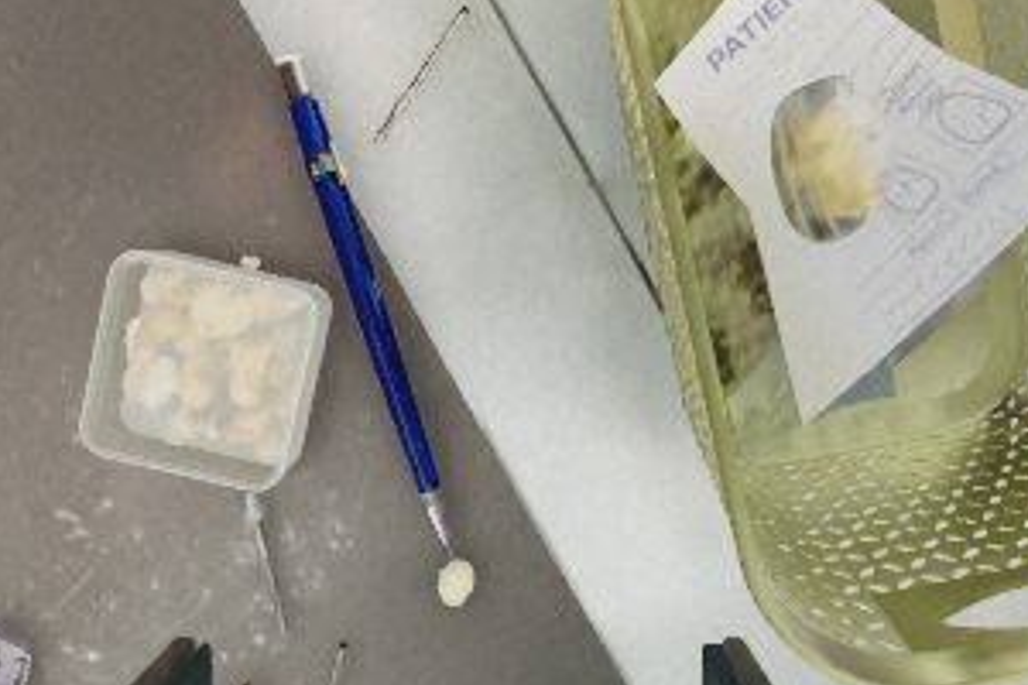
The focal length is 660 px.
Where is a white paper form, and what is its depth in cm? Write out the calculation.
Pixel: (868, 285)
Opposite edges: (715, 13), (965, 283)
Apparent span = sqrt((965 - 715)^2 + (283 - 13)^2) = 368 px
True span ≈ 9.5 cm
Depth = focal length * true span / apparent span = 660 * 9.5 / 368 = 17.0 cm
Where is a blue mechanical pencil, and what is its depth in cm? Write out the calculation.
Pixel: (378, 320)
Opposite edges: (300, 99), (448, 544)
Apparent span = sqrt((448 - 300)^2 + (544 - 99)^2) = 469 px
True span ≈ 13.0 cm
Depth = focal length * true span / apparent span = 660 * 13.0 / 469 = 18.3 cm
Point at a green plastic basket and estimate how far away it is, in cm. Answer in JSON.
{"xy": [697, 303], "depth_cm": 10.8}
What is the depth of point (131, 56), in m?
0.19
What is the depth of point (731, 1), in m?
0.17
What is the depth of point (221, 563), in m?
0.20
